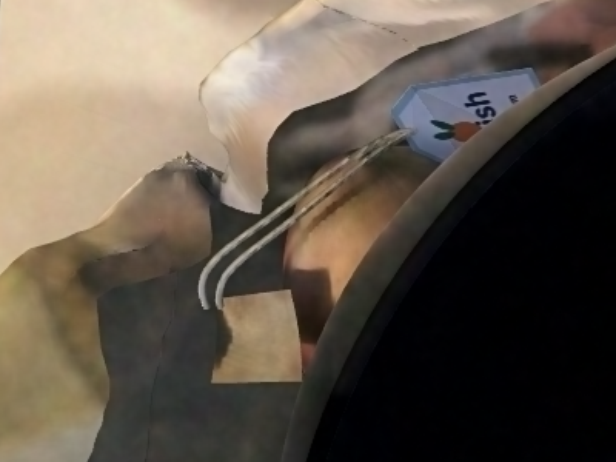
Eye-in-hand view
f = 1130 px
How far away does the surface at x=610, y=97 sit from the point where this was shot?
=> 19.1 cm
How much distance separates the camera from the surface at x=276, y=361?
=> 22.0 cm
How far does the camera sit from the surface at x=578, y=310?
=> 21.7 cm
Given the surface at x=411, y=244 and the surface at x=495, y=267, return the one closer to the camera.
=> the surface at x=411, y=244
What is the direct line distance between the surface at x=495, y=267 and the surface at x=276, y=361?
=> 4.6 cm
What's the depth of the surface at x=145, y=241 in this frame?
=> 22.9 cm
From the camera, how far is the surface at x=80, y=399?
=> 20.1 cm
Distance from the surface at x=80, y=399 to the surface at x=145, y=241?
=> 4.1 cm
